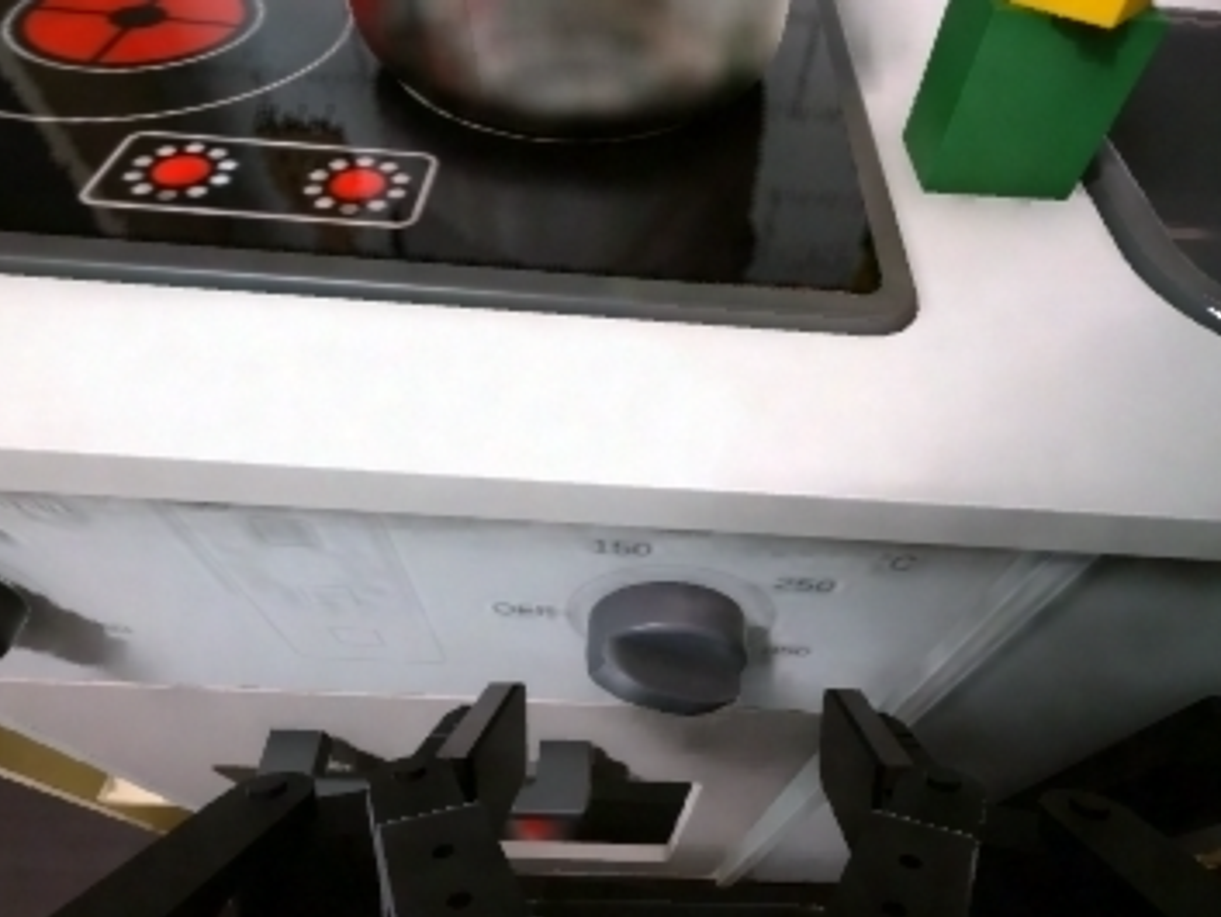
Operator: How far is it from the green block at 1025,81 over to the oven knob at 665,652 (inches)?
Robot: 5.8 inches
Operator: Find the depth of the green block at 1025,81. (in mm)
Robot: 150 millimetres
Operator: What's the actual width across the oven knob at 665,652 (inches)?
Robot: 1.5 inches
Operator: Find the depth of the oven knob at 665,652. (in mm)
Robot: 162 millimetres
